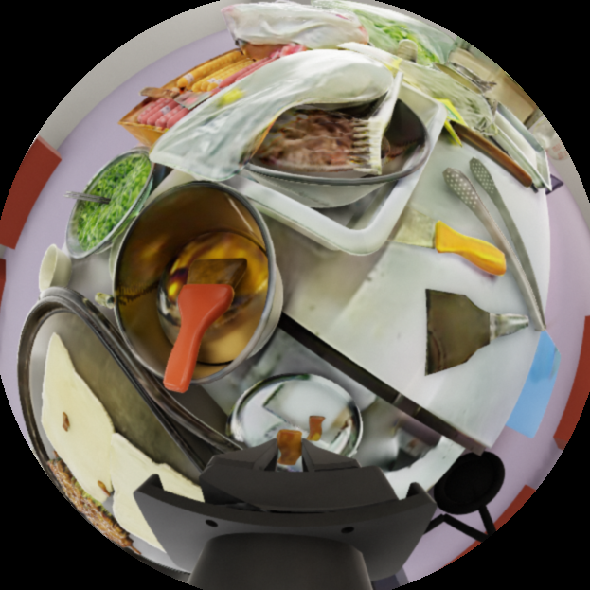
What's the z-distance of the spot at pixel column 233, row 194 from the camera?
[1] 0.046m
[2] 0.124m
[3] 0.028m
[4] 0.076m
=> 2
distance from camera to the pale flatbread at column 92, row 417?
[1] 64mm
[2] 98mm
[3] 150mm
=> 3
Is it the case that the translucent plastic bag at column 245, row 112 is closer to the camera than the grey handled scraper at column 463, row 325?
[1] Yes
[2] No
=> 1
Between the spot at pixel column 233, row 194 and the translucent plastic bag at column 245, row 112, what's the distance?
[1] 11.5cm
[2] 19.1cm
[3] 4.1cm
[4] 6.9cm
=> 4
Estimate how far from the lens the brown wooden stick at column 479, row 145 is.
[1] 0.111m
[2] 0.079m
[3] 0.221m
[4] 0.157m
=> 3
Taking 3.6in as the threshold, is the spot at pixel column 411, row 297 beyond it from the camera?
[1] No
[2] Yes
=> 2
